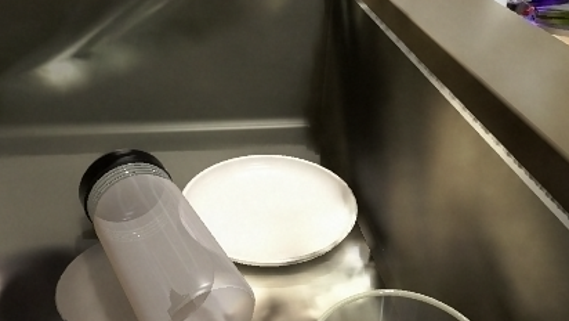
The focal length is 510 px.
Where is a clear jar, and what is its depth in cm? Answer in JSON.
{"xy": [173, 270], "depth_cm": 30.8}
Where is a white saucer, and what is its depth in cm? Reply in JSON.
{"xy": [245, 193], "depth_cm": 48.2}
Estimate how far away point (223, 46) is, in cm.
53.9
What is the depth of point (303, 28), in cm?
54.9
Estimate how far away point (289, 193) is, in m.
0.490
